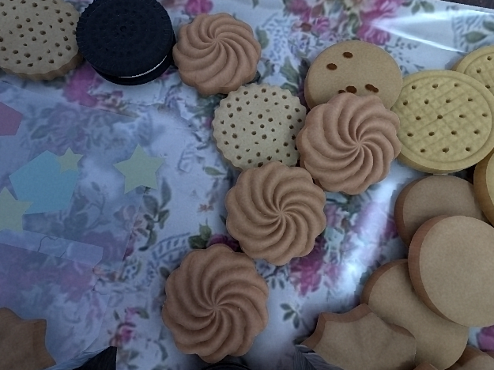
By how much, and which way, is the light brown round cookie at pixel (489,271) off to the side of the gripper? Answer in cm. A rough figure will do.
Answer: 11 right
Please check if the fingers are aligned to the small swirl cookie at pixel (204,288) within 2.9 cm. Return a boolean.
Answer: True
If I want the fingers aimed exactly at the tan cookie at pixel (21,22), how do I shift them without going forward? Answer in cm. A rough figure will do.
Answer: 9 left, then 13 up
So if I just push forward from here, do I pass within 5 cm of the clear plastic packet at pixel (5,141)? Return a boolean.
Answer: False
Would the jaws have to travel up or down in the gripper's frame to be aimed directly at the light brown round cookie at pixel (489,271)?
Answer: up
